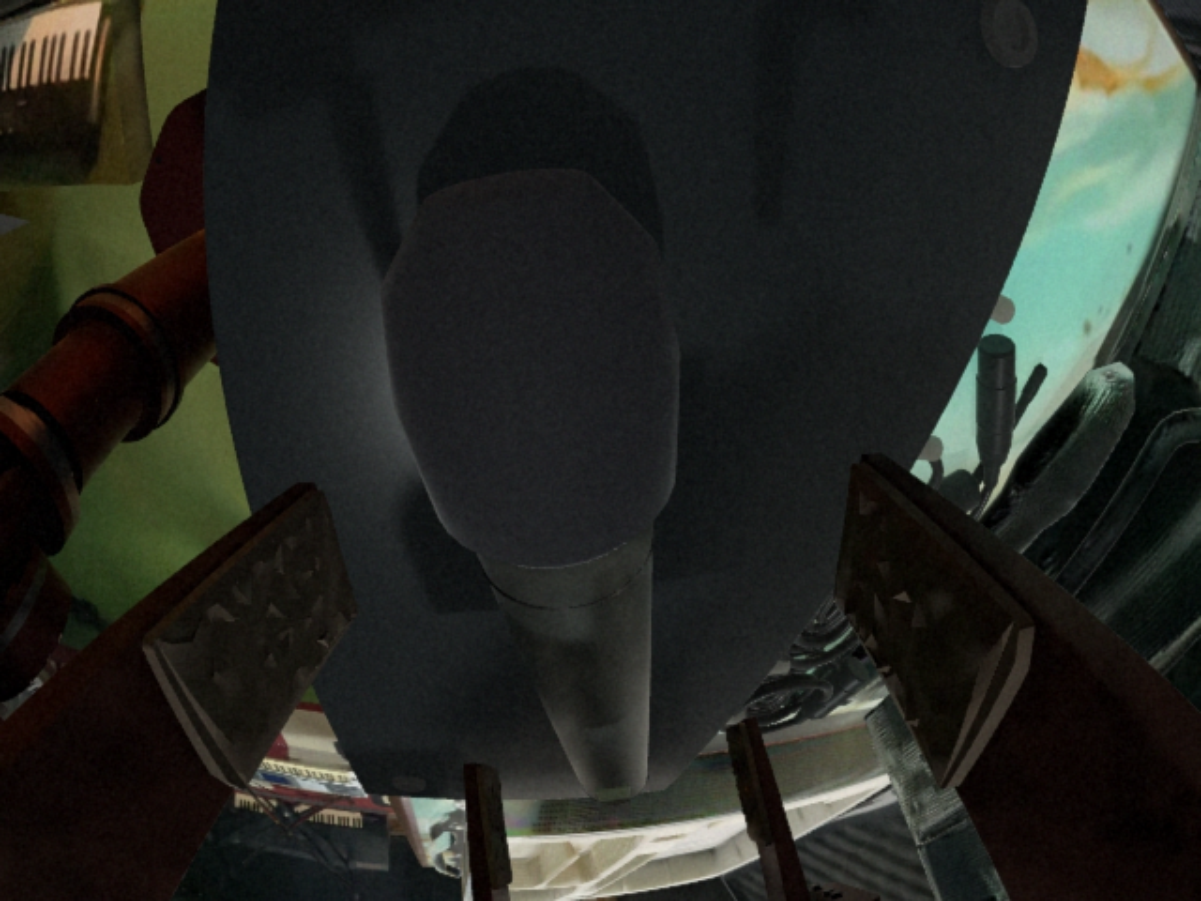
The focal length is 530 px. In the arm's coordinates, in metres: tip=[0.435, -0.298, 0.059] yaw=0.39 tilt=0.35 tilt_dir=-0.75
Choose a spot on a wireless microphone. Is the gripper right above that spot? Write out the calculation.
Wireless microphone: at (584, 421)
Going straight down, the gripper lands at: (573, 495)
Error right in the image ~ 0.003 m
Error up in the image ~ 0.014 m
Image right, in the arm's axes = (cos(yaw), sin(yaw)) = (cos(0.39), sin(0.39)) = (0.925, 0.380)
Image up, in the arm's axes = (-sin(yaw), cos(yaw)) = (-0.380, 0.925)
Move = error right * image right + error up * image up = 0.003 * (0.925, 0.380) + 0.014 * (-0.380, 0.925) = (-0.003, 0.014) m
Target = tip + move = (0.435, -0.298) + (-0.003, 0.014) = (0.432, -0.284) m
Distance to move = sqrt((-0.003)**2 + 0.014**2) = 0.014 m
Lined up (within 0.02 m)? 0.014 < 0.02, so yes
